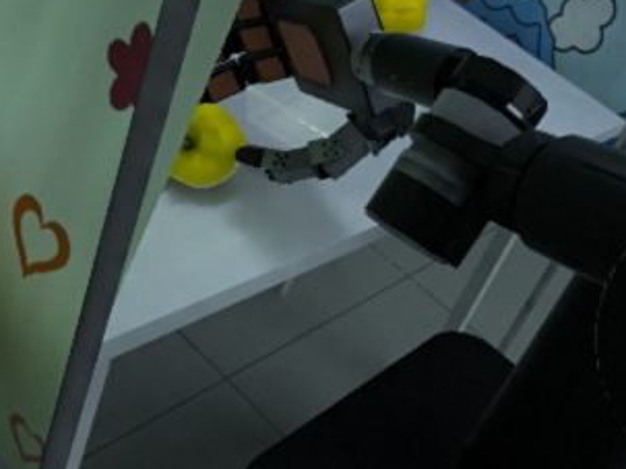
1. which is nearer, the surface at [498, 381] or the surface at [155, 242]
the surface at [155, 242]
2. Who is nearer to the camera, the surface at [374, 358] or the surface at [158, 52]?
the surface at [158, 52]
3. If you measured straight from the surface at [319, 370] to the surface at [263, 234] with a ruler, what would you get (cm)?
approximately 100 centimeters
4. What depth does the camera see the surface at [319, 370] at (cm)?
approximately 178 centimeters
